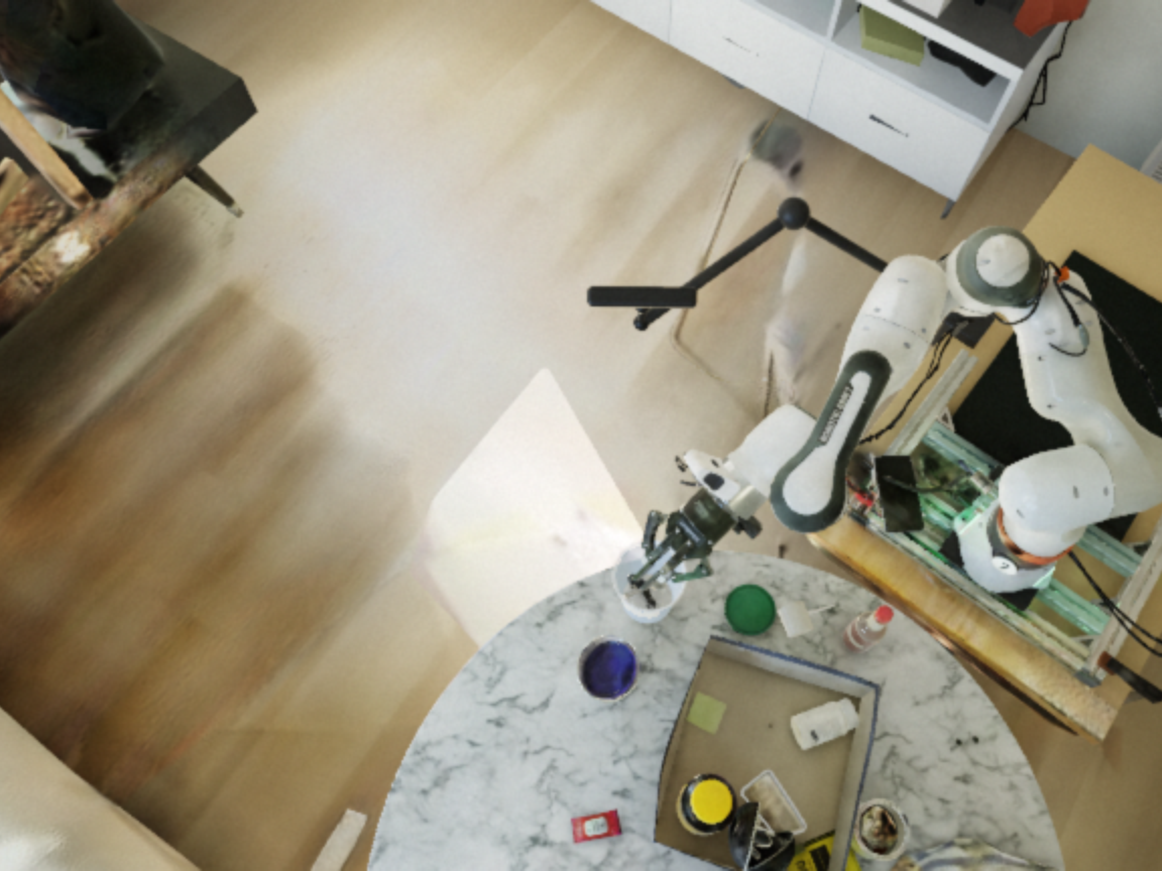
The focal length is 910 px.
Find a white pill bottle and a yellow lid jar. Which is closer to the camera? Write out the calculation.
White pill bottle: at (838, 714), depth: about 141.0 cm
Yellow lid jar: at (713, 827), depth: about 125.8 cm
Compare the depths: 125.8 < 141.0
Closer: yellow lid jar
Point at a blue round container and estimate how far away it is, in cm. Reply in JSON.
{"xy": [602, 680], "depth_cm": 136.0}
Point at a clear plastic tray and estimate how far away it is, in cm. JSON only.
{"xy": [775, 813], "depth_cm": 139.0}
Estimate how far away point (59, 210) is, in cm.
214.4
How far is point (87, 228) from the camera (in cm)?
217.9
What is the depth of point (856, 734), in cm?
143.5
